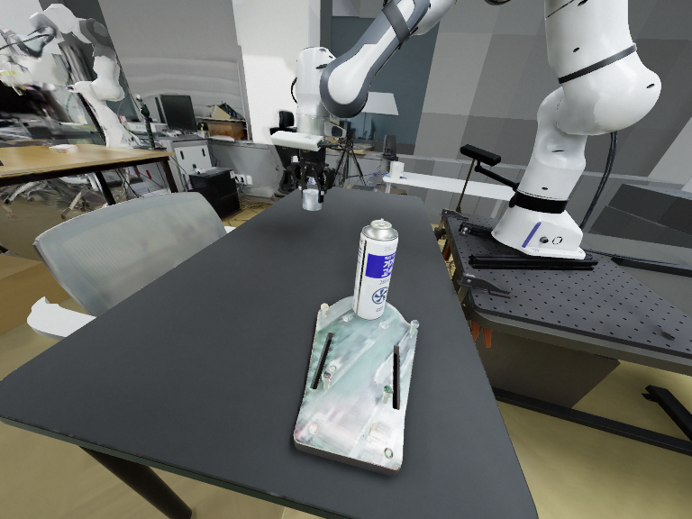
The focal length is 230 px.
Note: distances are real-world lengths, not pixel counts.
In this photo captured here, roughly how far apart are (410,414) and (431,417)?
0.028 meters

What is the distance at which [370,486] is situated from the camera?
24.5 cm

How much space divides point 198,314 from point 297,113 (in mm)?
515

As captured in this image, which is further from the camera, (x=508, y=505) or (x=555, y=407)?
(x=555, y=407)

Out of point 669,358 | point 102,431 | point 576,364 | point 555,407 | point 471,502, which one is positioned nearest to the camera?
point 471,502

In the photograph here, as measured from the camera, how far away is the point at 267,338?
0.399 m

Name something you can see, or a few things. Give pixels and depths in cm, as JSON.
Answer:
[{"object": "pale green slab", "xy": [363, 414], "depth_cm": 28.7}]

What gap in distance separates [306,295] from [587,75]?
2.315ft

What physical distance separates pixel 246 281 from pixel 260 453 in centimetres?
34.6

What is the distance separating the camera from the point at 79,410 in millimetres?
287

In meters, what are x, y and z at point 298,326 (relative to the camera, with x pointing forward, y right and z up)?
(0.426, -0.088, -0.126)

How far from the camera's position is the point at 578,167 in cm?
52.9

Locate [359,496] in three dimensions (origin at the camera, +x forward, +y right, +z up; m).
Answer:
(0.238, 0.015, -0.247)

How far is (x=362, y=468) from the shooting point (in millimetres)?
257

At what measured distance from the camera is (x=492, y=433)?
296 millimetres

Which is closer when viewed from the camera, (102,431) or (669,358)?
(102,431)

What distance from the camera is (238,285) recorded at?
0.517m

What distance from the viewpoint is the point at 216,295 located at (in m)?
0.484
